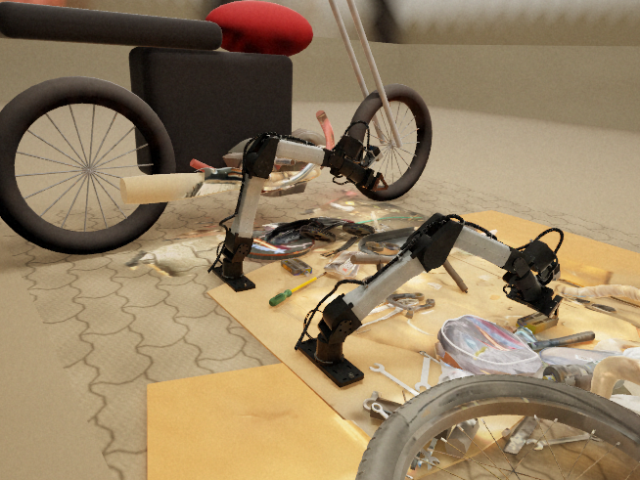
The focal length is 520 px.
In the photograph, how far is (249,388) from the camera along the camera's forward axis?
1126 mm

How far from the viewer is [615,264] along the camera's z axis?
1941 millimetres

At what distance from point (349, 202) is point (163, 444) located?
183.7 cm

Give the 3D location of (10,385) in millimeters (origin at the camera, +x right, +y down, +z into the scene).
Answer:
(-661, 312, 1127)

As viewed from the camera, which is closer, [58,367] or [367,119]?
[58,367]

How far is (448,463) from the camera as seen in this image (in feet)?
3.107

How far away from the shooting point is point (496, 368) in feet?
3.832

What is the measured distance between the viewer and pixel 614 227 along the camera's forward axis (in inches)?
96.91

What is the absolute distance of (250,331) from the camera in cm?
136.9

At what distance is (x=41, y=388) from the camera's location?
3.680 ft

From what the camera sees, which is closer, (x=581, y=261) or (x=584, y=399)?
(x=584, y=399)

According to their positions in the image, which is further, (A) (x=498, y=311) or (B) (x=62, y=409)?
(A) (x=498, y=311)

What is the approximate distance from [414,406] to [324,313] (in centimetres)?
35.8

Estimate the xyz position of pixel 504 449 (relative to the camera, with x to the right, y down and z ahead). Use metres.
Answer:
(0.359, 0.407, 0.986)

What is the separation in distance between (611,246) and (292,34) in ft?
5.220

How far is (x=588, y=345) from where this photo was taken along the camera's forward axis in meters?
1.374

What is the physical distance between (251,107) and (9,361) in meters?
1.270
